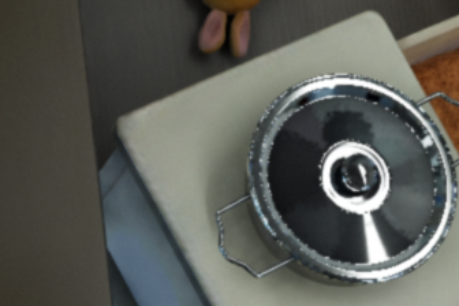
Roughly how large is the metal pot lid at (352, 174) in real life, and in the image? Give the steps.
Real span ≈ 9.8 cm
Opposite edges: (352, 76), (352, 281)
Apparent span = 281 - 76 = 205 px
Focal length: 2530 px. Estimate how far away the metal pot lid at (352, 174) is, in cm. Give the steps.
Depth = focal length × real span / apparent span = 2530 × 9.8 / 205 = 120.9 cm
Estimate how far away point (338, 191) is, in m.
1.141
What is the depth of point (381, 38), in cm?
121.0
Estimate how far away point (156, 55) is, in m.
1.289
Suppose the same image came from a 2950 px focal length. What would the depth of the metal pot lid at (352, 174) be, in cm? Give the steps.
Depth = focal length × real span / apparent span = 2950 × 9.8 / 205 = 141.0 cm
